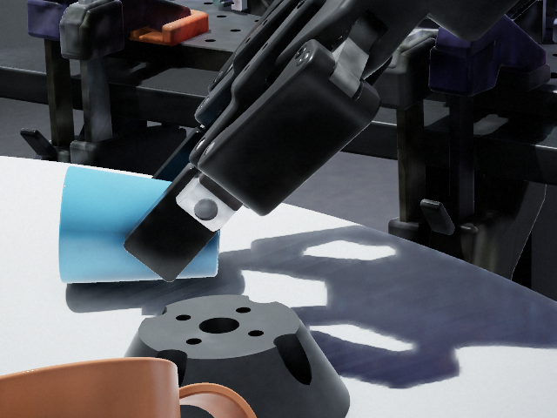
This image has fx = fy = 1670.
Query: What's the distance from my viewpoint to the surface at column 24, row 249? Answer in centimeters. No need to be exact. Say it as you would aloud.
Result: Sixty-two centimetres
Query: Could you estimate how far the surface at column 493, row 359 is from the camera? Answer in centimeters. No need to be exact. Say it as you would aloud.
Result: Fifty-one centimetres
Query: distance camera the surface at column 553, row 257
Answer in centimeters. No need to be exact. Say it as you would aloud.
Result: One hundred nine centimetres
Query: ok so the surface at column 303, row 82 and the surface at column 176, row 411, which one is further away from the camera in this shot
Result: The surface at column 303, row 82
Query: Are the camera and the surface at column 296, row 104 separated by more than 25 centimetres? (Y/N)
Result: Y
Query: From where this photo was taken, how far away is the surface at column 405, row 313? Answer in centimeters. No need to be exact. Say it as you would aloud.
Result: Fifty-five centimetres
